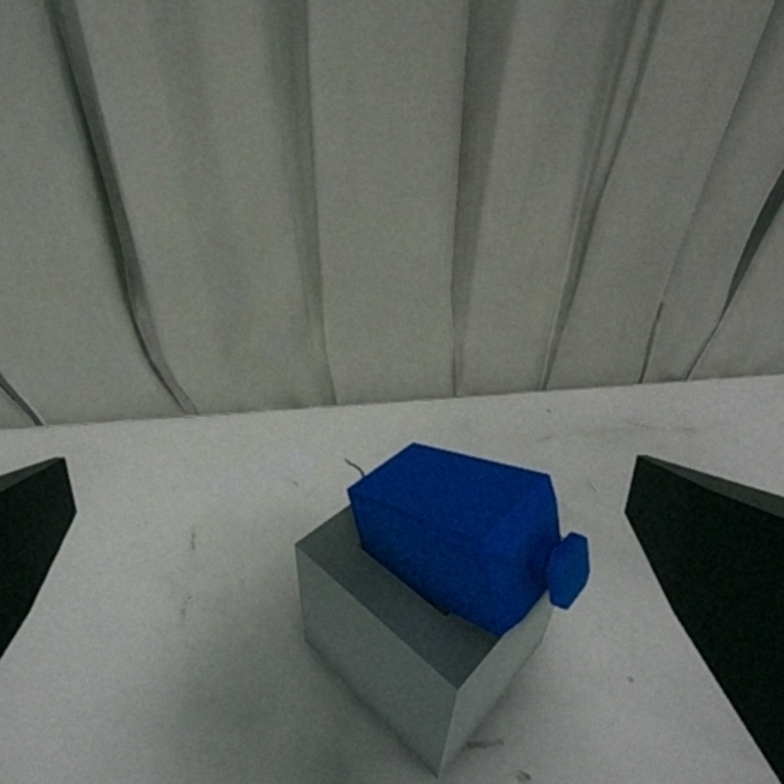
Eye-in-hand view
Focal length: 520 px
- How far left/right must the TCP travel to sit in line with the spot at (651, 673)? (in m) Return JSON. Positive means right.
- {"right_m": 0.156}
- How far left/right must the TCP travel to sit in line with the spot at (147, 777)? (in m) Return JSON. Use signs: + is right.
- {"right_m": -0.090}
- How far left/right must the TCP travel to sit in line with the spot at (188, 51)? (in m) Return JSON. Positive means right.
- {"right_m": -0.097}
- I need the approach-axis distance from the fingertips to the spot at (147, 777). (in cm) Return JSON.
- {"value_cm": 8.7}
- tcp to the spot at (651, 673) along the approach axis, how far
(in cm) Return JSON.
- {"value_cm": 13.1}
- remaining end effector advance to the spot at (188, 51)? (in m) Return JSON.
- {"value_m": 0.302}
